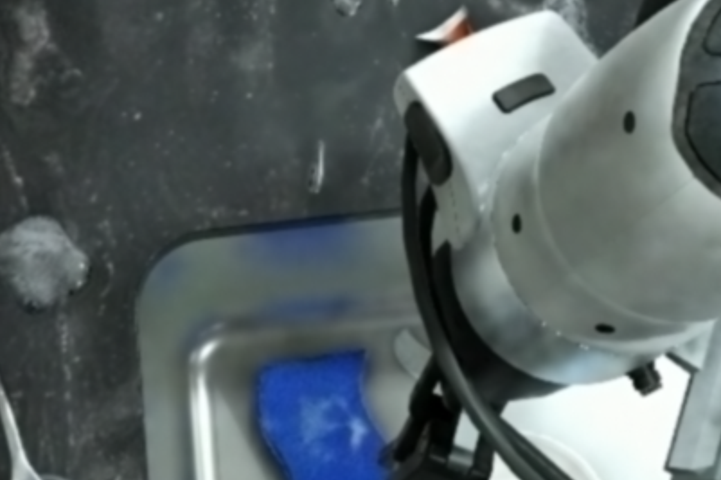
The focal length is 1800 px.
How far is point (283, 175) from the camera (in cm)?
105.1
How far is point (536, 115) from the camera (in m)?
0.615
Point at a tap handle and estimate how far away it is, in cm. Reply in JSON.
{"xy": [24, 479], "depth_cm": 96.9}
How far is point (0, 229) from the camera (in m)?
1.074
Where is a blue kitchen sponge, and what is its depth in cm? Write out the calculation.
Pixel: (333, 461)
Endpoints: (273, 452), (381, 433)
Apparent size = sqrt((381 - 273)**2 + (452 - 433)**2) = 110 px
Real size ~ 6.9 cm
Distance from the camera = focal length * real size / apparent size = 1800 * 6.9 / 110 = 112.9 cm
